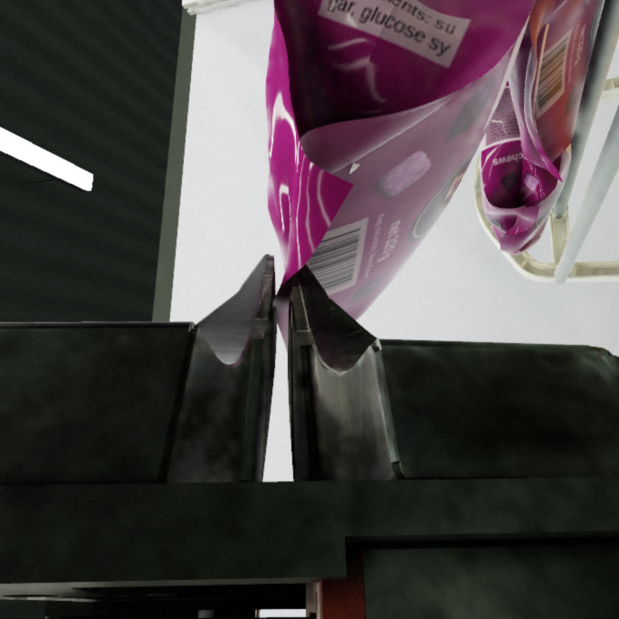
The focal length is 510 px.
Operator: How far is the purple candy bag at pixel (347, 196) located from point (297, 567), in inches? Round it. Answer in a sentence.
Robot: The purple candy bag at pixel (347, 196) and point (297, 567) sit about 4 in from each other.
Operator: How far is point (589, 149) located from point (399, 507), in inches? Round it. Tell me briefly.
Robot: Point (589, 149) and point (399, 507) sit about 30 in from each other.
Operator: How far is point (206, 246) located from point (394, 247), in inches? Round it. Tell me briefly.
Robot: Point (206, 246) and point (394, 247) sit about 28 in from each other.
Operator: How far is point (547, 253) located from point (371, 202), in inches? Round it. Tell me briefly.
Robot: Point (547, 253) and point (371, 202) sit about 24 in from each other.
Operator: Which is nearer to us in this shot, point (394, 247) or the purple candy bag at pixel (347, 196)? Answer in a sentence.
Robot: Between the purple candy bag at pixel (347, 196) and point (394, 247), the nearer to the camera turns out to be the purple candy bag at pixel (347, 196).
Operator: What's the distance to point (206, 246) from the camera position, in inches? Round it. Tell me briefly.
Robot: The distance between the lens and point (206, 246) is 33 in.
